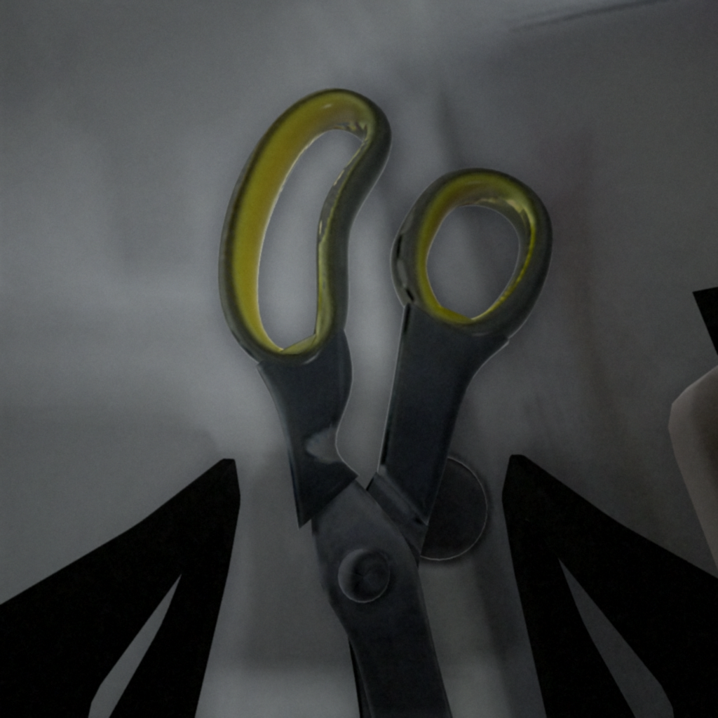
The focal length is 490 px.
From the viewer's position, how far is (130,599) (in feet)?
0.22

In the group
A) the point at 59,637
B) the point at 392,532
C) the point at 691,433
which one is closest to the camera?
the point at 59,637

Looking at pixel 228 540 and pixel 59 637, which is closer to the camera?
pixel 59 637

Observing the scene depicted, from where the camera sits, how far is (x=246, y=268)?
0.13 metres

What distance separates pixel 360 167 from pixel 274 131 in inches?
1.06

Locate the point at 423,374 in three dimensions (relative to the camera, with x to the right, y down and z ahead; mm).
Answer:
(16, 4, 123)

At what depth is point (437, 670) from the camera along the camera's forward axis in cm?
11.1

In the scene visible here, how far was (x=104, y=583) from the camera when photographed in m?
0.07

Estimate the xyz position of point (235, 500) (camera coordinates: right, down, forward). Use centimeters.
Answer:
(-2.9, 3.4, 11.6)

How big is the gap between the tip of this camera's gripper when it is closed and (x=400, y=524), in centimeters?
1.5

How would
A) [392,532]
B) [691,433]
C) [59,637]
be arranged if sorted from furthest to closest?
[392,532] → [691,433] → [59,637]

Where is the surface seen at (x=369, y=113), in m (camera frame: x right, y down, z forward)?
(0.003, -0.070, 0.139)

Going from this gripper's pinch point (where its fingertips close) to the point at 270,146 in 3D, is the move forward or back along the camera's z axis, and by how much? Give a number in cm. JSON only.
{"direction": "forward", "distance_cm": 1.9}

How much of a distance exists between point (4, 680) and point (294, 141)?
131mm

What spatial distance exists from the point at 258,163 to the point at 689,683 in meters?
0.14

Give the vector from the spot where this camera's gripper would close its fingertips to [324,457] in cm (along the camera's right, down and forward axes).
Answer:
(-1.1, -0.4, 0.2)

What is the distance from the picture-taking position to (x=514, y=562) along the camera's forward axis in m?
0.11

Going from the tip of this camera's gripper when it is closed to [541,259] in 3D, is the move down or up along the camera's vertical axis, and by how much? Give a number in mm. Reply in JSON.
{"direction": "up", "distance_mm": 54}

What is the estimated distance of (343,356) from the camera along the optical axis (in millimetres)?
124

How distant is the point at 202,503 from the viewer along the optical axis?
0.09m

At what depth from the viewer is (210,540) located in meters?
0.10

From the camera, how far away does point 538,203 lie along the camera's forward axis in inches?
5.21

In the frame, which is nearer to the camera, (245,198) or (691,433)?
(691,433)

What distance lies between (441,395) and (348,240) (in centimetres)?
5.0

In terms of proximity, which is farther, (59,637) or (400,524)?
(400,524)

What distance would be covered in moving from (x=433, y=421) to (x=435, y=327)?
24 mm

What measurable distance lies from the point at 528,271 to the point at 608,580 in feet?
0.26
